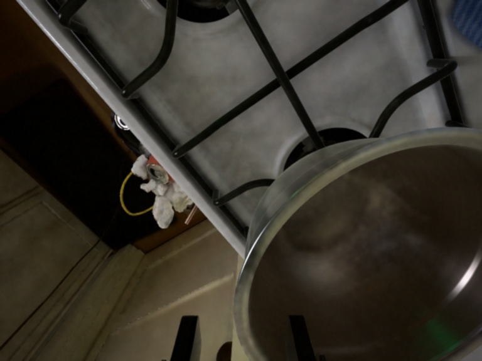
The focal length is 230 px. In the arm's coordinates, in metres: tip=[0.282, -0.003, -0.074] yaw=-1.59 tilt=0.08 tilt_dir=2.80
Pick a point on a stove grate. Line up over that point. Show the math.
Stove grate: at (260, 37)
Where the gripper would land: (243, 307)
Gap right in the picture ≈ 0.010 m
Gap up in the picture ≈ 0.125 m
Picture right, in the arm's axes = (cos(yaw), sin(yaw)) = (cos(-1.59), sin(-1.59)) = (-0.019, -1.000)
Picture up, in the arm's axes = (-sin(yaw), cos(yaw)) = (1.000, -0.019)
Move = gap right × picture right + gap up × picture up = 0.010 × (-0.019, -1.000) + 0.125 × (1.000, -0.019) = (0.125, -0.012) m
Target = tip + move = (0.282, -0.003) + (0.125, -0.012) = (0.407, -0.015) m
Distance to move = √(0.125² + (-0.012)²) = 0.126 m
Lined up already (within 0.02 m)? 0.126 ≥ 0.02, so no
